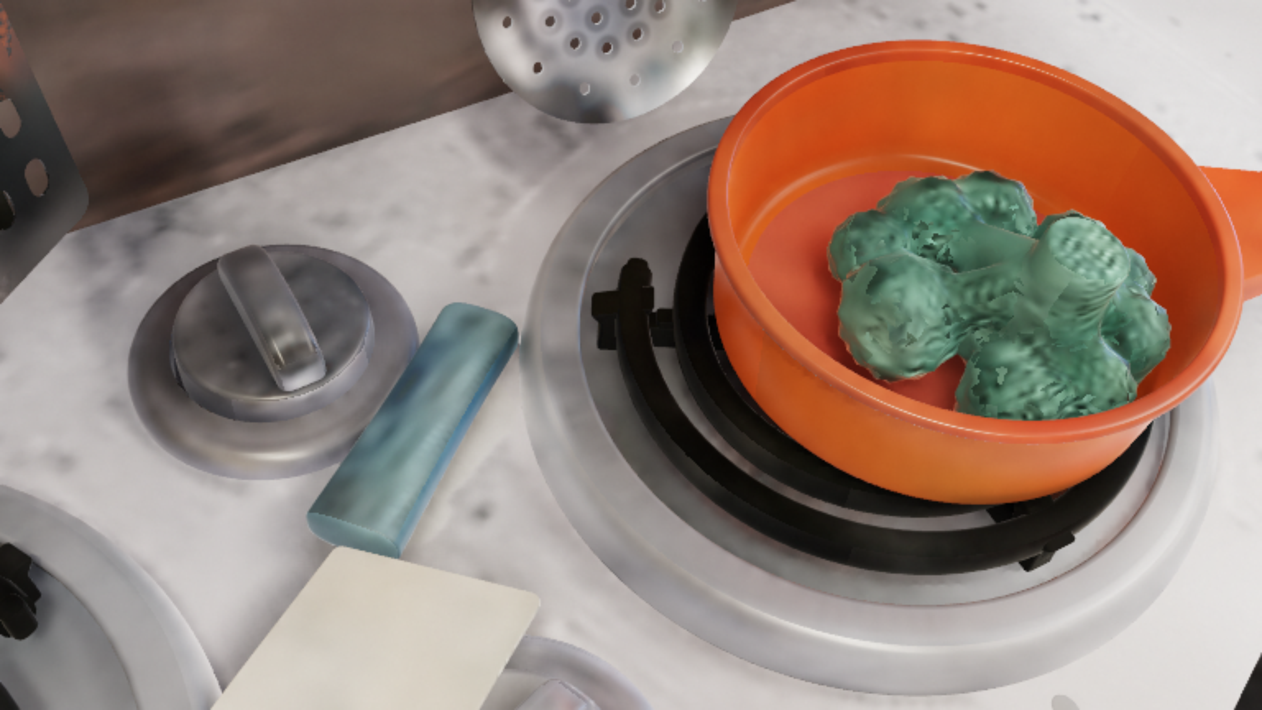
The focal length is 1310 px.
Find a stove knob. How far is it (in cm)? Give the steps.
Position in the image: (248, 319)
Endpoints: (174, 319), (371, 355)
Size in pixels = √((371 − 174)² + (355 − 319)²) = 200 px
Real size ≈ 3.7 cm
Depth = focal length × real size ÷ size in pixels = 1310 × 3.7 ÷ 200 = 24.2 cm
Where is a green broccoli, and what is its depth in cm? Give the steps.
Position in the image: (1016, 309)
Endpoints: (833, 232), (1155, 366)
Size in pixels = √((1155 − 833)² + (366 − 232)²) = 349 px
Real size ≈ 5.8 cm
Depth = focal length × real size ÷ size in pixels = 1310 × 5.8 ÷ 349 = 21.8 cm
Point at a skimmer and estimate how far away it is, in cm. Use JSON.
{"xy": [564, 63], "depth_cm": 21.0}
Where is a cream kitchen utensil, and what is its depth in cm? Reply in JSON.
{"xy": [378, 615], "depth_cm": 20.9}
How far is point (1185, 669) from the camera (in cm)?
22.6
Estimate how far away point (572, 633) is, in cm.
22.2
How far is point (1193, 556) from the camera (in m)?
0.240
